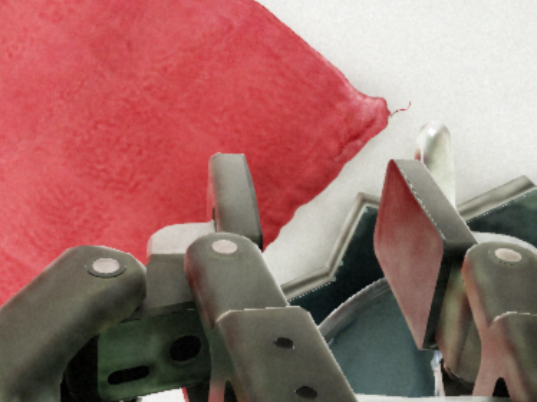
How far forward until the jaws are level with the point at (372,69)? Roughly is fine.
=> 9 cm
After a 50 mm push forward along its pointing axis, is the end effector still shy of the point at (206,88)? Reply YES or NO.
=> YES
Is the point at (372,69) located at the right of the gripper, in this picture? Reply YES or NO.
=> YES
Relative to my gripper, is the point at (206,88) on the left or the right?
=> left
